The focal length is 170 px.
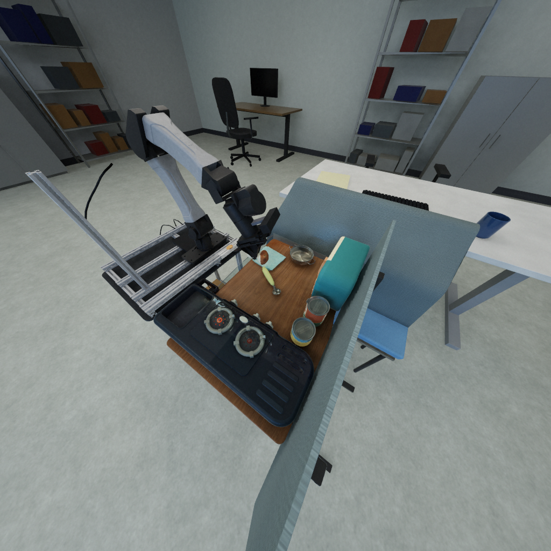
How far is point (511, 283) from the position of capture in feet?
3.28

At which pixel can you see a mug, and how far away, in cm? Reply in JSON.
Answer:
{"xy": [487, 228], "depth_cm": 75.9}

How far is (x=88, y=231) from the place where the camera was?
41.8 centimetres

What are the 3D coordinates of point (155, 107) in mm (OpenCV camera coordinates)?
(-295, -414, 418)

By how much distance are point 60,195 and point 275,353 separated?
0.59 m

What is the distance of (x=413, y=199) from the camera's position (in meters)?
1.03

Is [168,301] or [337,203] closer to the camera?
[168,301]

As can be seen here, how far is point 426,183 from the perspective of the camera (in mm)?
1178

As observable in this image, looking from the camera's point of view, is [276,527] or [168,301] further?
[168,301]

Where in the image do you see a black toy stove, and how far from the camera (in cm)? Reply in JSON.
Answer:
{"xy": [198, 330], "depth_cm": 47.8}

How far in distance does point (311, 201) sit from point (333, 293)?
1.728 feet

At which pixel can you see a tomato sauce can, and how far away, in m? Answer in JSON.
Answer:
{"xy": [318, 315], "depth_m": 0.475}

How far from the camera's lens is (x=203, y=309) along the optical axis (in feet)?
1.71

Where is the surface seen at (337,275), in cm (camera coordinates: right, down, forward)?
(17.4, 0.1, 47.6)

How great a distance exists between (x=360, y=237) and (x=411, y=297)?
0.32 m

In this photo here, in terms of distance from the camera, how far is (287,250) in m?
0.77

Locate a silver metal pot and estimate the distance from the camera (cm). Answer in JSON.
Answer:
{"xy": [299, 257], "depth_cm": 73.5}

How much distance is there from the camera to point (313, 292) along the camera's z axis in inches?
21.53

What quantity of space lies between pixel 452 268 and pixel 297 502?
2.687 ft

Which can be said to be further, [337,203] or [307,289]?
[337,203]

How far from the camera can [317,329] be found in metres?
0.53
